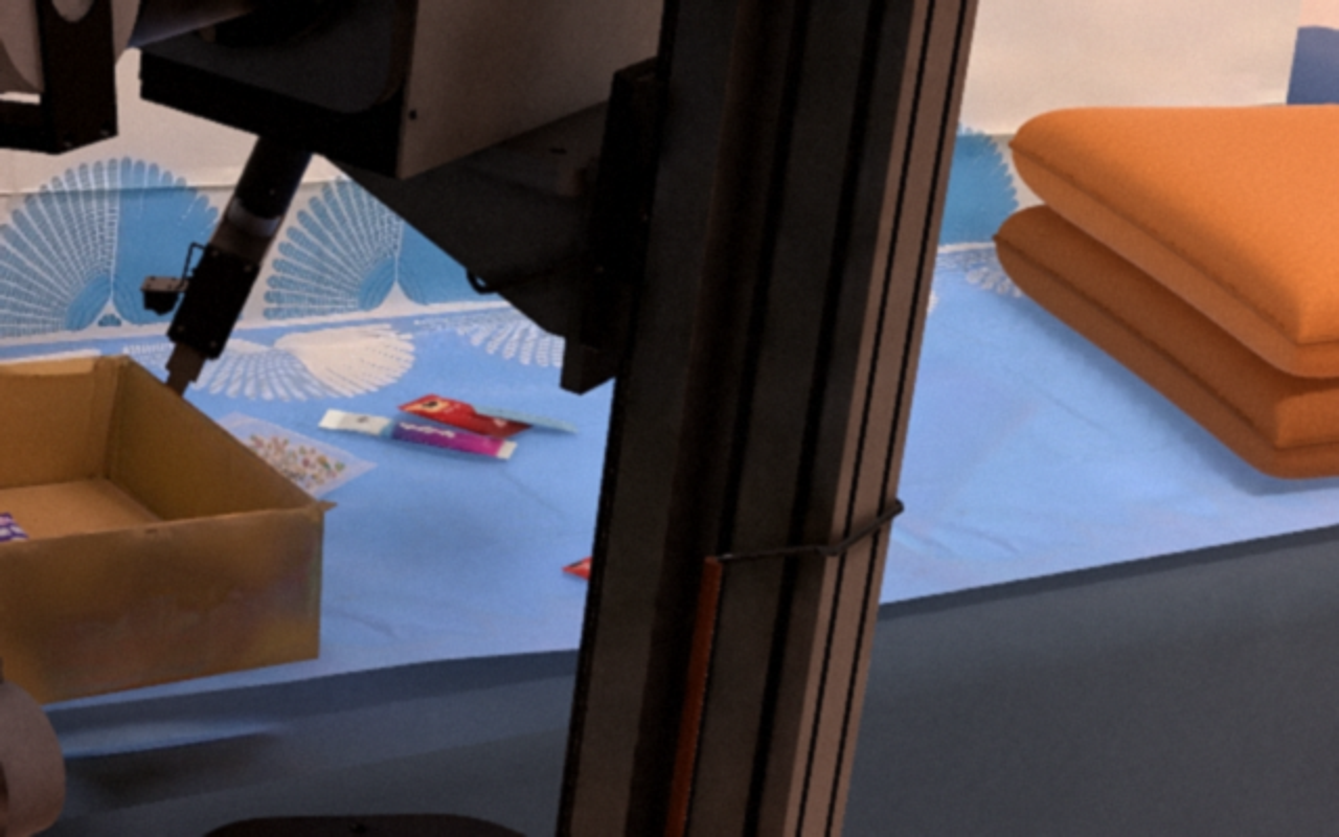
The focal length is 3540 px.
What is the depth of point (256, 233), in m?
2.68
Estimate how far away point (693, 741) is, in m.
1.85
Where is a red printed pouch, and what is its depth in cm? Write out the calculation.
Location: (438, 406)
Edges: (414, 401), (518, 432)
Apparent size = sqrt((518 - 414)**2 + (432 - 401)**2) = 109 px
Physical size ~ 9.6 cm
Depth = focal length * physical size / apparent size = 3540 * 9.6 / 109 = 311.8 cm
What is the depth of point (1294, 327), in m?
2.98
